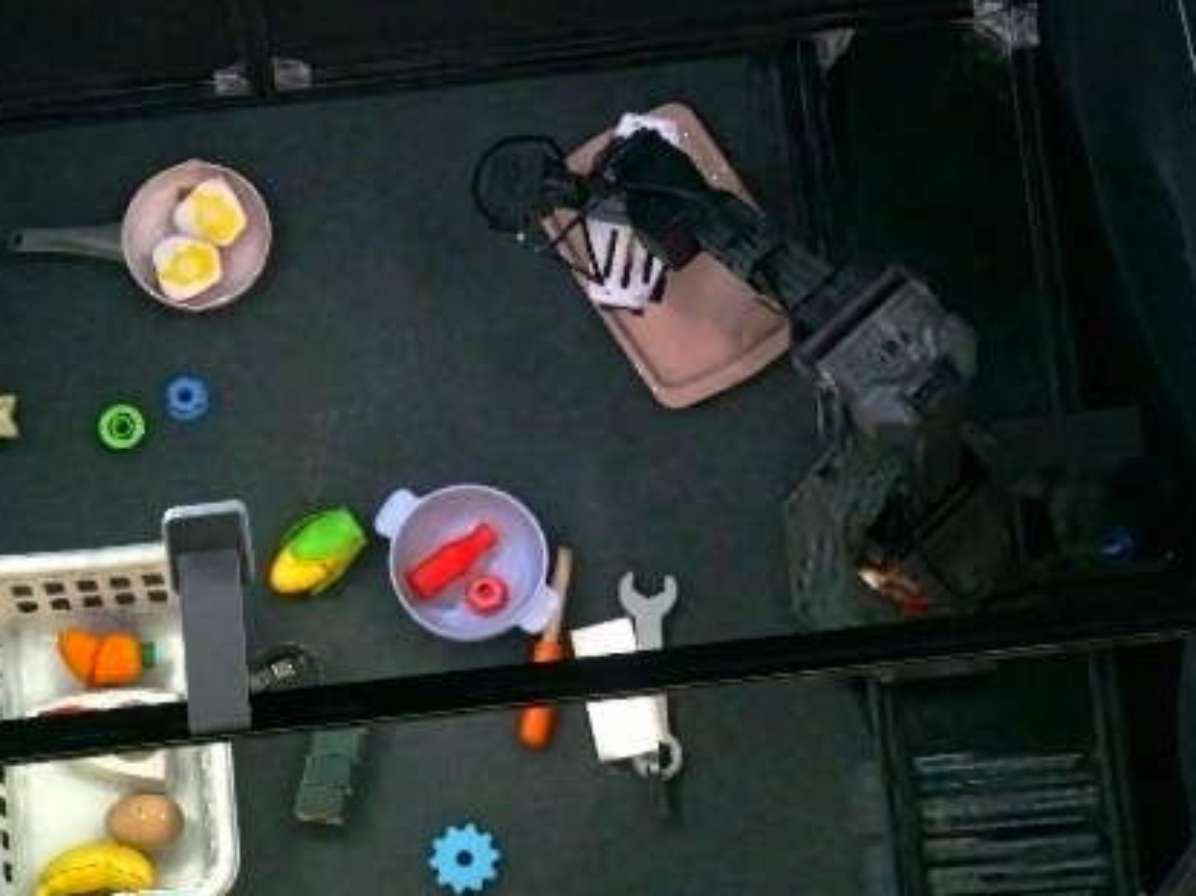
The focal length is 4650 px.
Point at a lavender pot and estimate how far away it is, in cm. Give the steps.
Location: (472, 504)
Endpoints: (456, 485), (479, 641)
Size in pixels = √((479 - 456)² + (641 - 485)²) = 158 px
True size ≈ 12.6 cm
Distance = focal length · true size / size in pixels = 4650 · 12.6 / 158 = 370.8 cm
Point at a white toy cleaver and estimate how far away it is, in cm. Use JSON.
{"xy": [628, 732], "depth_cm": 355.0}
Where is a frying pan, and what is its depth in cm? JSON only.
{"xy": [114, 238], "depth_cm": 363.9}
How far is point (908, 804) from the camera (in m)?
3.527
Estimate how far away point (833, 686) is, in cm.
357.1
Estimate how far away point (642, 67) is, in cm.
370.1
